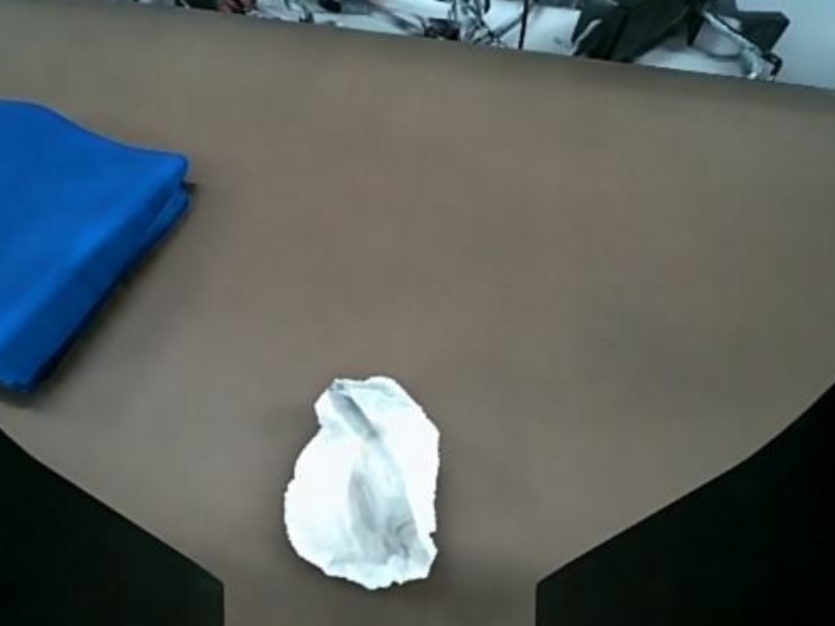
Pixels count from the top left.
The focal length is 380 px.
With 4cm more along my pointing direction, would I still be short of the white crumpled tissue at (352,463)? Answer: yep
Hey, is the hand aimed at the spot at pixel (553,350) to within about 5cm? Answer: nope
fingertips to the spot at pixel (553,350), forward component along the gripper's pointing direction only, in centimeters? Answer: about 13cm
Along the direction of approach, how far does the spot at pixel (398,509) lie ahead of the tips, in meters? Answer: about 0.06m
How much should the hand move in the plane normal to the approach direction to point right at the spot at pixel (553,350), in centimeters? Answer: 10cm to the right, then 6cm up
